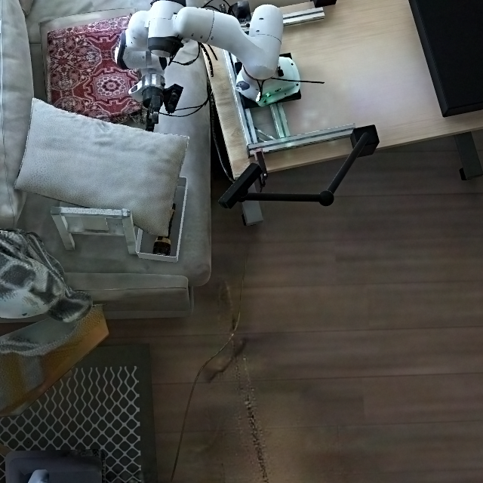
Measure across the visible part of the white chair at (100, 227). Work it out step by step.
Real size ≈ 27.0 cm
Endpoints: (56, 225), (134, 230)
Apparent size = √((134 − 56)² + (230 − 225)²) = 78 px
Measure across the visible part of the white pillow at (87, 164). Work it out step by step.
Real size ≈ 54.4 cm
Endpoints: (25, 149), (177, 187)
Apparent size = √((177 − 25)² + (187 − 149)²) = 157 px
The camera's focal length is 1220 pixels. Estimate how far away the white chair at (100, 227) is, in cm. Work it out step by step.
Distance = focal length × real size / apparent size = 1220 × 27.0 / 78 = 422.3 cm
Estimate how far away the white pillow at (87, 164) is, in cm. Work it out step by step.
Distance = focal length × real size / apparent size = 1220 × 54.4 / 157 = 422.7 cm
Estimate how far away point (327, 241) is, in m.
5.054
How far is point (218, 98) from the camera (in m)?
4.377
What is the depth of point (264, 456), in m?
4.806
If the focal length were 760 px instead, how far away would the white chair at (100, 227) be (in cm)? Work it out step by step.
Distance = focal length × real size / apparent size = 760 × 27.0 / 78 = 263.1 cm
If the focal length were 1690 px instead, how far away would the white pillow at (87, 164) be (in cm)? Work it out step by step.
Distance = focal length × real size / apparent size = 1690 × 54.4 / 157 = 585.6 cm
